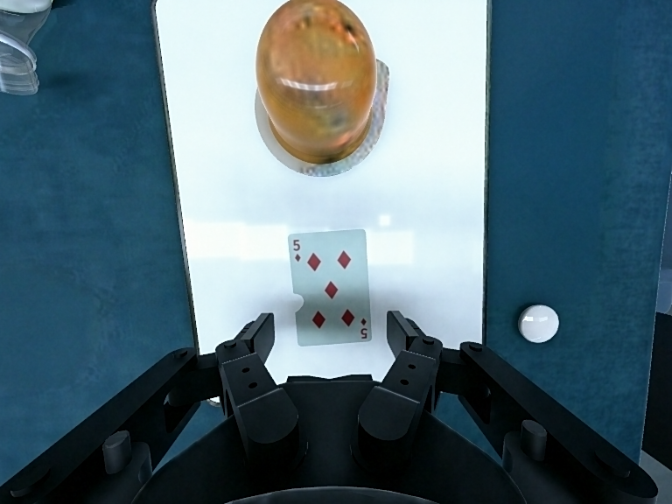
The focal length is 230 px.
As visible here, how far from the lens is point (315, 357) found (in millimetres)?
173

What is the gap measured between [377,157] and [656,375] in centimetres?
42.9

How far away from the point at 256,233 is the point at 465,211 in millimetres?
152

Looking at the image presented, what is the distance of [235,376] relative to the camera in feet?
0.239

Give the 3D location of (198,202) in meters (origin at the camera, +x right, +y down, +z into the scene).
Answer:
(-0.098, -0.035, 0.160)

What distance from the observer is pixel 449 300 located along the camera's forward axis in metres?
0.170

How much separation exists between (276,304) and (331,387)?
0.102m

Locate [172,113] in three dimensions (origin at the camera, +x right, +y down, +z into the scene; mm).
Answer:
(-111, -95, 154)

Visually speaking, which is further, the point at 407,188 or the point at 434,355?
the point at 407,188

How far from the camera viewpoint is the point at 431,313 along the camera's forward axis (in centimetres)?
17.1

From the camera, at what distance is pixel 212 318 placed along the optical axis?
0.168 m

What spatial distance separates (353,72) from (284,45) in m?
0.032

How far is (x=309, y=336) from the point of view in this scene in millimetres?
170

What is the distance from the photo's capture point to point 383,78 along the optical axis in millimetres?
152

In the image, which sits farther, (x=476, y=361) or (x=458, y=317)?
(x=458, y=317)

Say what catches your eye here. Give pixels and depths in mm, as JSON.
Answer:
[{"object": "playing card", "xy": [327, 302], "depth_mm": 168}, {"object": "orange jelly cup", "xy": [326, 89], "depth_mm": 103}, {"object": "white disc", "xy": [534, 320], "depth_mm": 168}]

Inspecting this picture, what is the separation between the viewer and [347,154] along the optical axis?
155 millimetres
